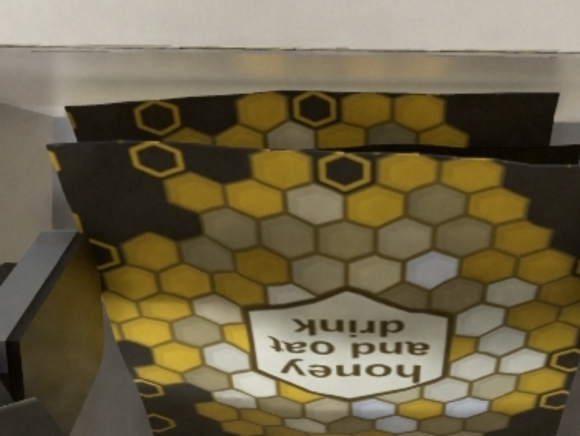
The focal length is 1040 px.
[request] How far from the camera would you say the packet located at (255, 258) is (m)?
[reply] 0.149
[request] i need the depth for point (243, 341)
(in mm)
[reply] 169
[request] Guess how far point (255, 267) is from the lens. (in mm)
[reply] 151
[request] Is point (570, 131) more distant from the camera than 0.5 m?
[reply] no
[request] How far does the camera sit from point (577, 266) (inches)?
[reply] 5.8
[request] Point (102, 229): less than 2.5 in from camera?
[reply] no
